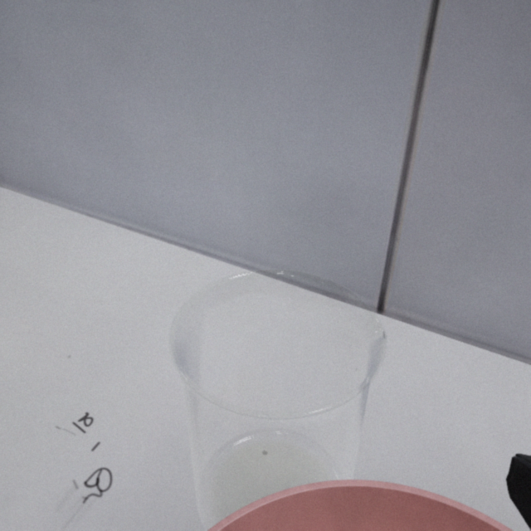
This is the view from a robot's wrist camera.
how far in front of the tool tip is the surface at (353, 52), along the approach
(Unit: millimetres) Answer: 199
Before approaching the surface at (353, 52), how far must I move horizontally and vertically to be lined up (millimetres)? Answer: 51 to the right; 146 up
Could you estimate how far the clear beaker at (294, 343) is from the camera (millimetres)? Answer: 247
Along the approach direction, how far must the gripper still advance to reach the surface at (306, 158) (millimetres)? Answer: 245
